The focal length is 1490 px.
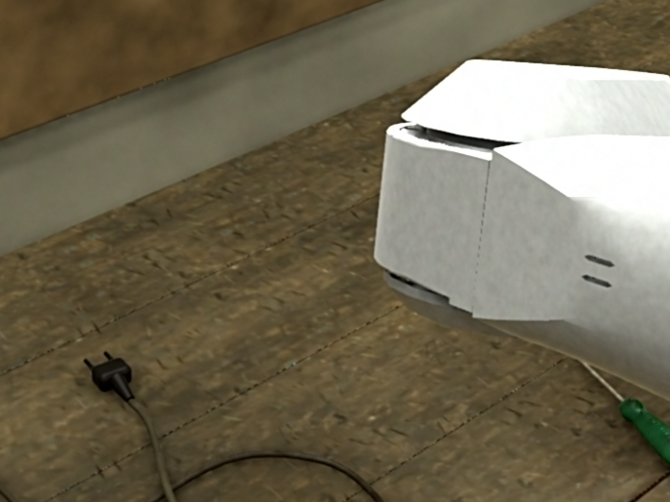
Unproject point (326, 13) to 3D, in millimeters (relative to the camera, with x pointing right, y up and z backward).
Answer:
(-9, 252, -1584)

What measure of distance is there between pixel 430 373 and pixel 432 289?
0.724 metres

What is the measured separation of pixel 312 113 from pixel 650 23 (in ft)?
1.696

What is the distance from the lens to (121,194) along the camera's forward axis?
59.62 inches

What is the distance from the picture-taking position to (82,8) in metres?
1.350

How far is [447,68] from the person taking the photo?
1.783 metres

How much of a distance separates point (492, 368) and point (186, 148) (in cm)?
43.9

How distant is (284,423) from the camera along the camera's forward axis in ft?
4.028

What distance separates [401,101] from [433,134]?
111.5 centimetres

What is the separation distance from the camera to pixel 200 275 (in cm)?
140.0

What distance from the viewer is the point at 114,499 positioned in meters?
1.145

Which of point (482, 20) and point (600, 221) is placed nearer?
point (600, 221)

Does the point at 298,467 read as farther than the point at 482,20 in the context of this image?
No

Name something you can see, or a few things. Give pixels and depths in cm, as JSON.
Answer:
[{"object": "green handled screwdriver", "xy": [655, 432], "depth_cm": 120.5}]

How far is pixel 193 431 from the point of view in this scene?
3.987 feet

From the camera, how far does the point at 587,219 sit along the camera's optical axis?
1.653 feet

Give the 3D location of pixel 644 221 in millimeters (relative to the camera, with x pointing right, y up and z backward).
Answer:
(102, 10, -488)

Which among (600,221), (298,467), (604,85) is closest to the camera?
(600,221)
